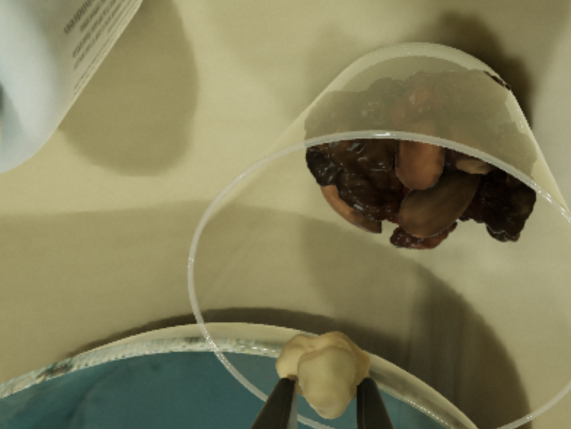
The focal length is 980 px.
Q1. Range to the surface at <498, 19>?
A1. Roughly 0.233 m from the viewpoint.

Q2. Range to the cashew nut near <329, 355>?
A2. Roughly 0.158 m from the viewpoint.

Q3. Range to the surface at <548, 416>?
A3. Roughly 0.313 m from the viewpoint.

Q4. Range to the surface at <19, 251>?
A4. Roughly 0.313 m from the viewpoint.

